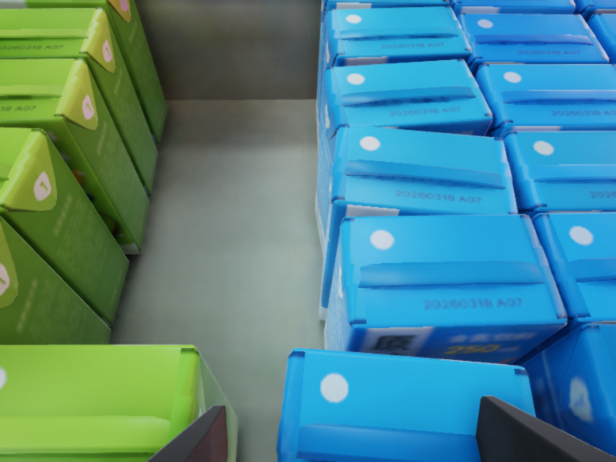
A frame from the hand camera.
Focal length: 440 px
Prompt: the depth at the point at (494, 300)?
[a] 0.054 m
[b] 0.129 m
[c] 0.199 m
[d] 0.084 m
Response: b

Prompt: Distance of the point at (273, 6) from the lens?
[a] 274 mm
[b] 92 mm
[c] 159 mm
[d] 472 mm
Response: a

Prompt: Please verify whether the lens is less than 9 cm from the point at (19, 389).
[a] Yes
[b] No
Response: b

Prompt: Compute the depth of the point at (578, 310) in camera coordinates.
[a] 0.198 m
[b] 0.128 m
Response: b

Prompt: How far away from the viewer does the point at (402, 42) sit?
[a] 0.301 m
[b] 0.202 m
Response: b

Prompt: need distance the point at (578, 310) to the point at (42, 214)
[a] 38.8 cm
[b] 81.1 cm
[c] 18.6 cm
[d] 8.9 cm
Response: c

